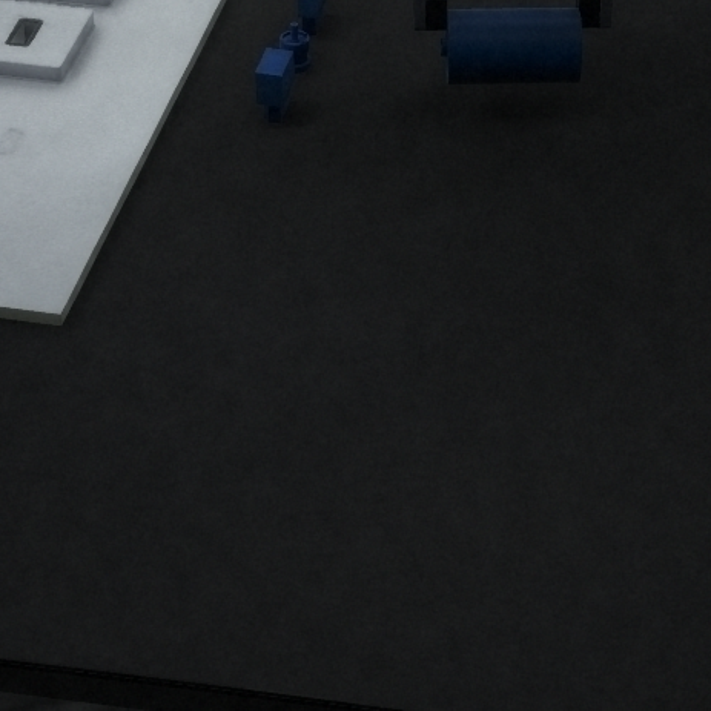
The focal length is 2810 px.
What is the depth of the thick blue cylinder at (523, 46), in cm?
123.6
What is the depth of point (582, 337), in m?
1.110
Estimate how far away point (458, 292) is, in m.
1.135
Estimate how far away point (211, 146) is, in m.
1.223
